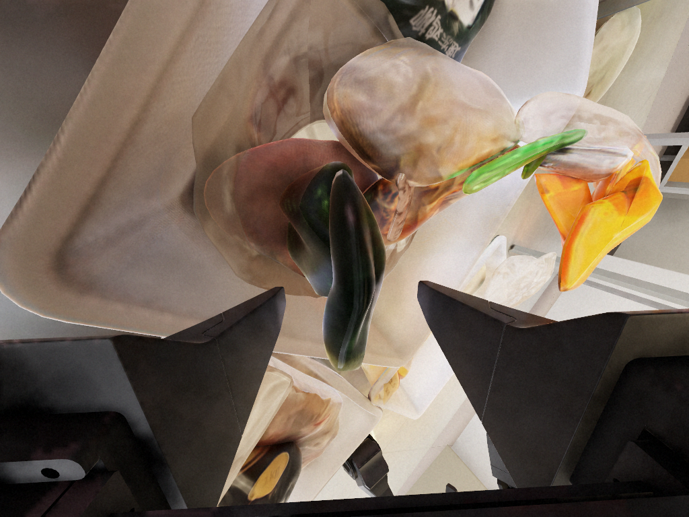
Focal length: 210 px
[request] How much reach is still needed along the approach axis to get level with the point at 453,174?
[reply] 10.9 cm ahead.
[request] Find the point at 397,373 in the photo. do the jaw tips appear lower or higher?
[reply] The jaw tips are higher in the photo.
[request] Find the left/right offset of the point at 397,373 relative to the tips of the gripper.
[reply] Roughly 10.5 cm to the right.
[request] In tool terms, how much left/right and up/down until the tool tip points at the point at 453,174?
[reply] Adjust 10.0 cm to the right and 6.2 cm up.
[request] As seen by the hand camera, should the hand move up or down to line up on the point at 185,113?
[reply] Head up to aim at the point at 185,113.
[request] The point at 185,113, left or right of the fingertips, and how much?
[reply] Roughly 9.5 cm to the left for the point at 185,113.
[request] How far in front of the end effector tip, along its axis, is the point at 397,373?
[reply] 21.6 cm along the approach axis.
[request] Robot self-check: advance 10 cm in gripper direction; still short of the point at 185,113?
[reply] no
